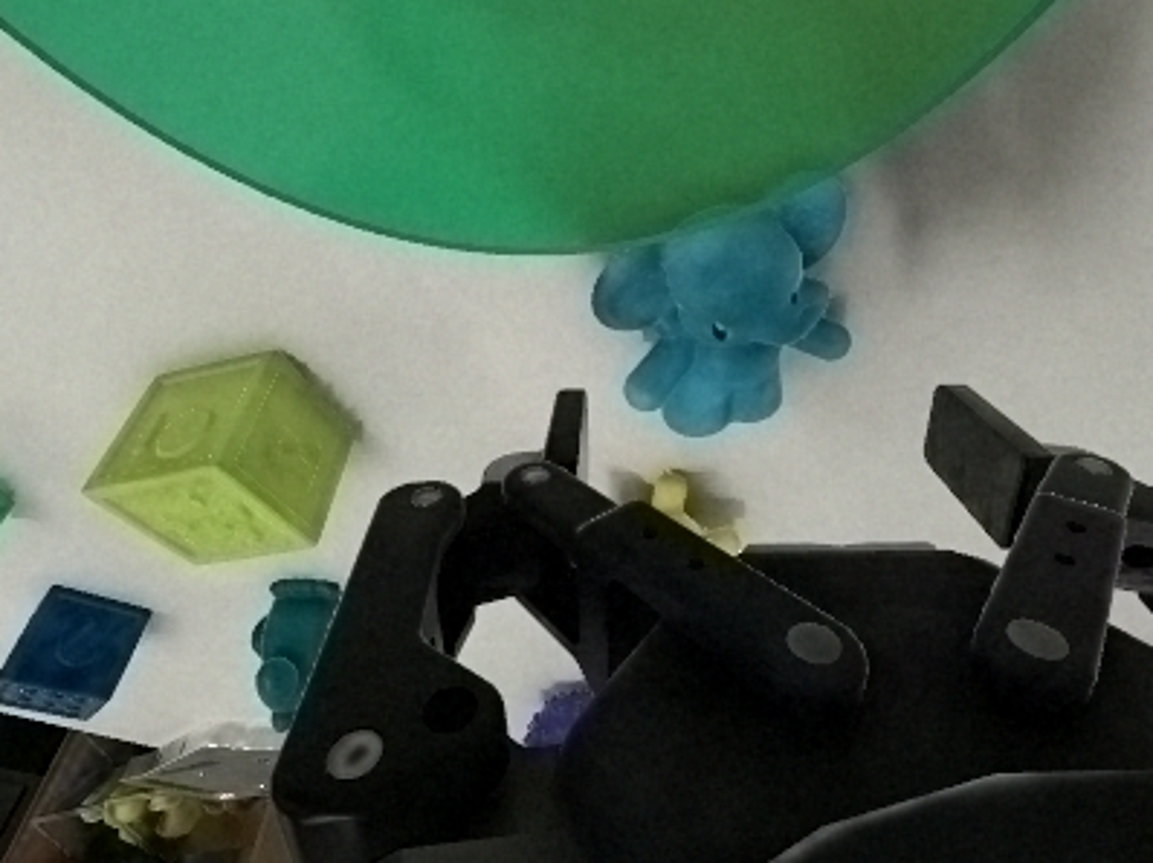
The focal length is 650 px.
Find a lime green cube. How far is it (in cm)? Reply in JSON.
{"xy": [224, 438], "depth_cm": 21.1}
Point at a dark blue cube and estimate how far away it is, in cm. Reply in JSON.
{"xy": [76, 664], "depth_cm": 37.1}
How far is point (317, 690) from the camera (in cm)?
7.4
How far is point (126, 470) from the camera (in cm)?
21.6
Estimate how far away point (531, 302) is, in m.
0.224
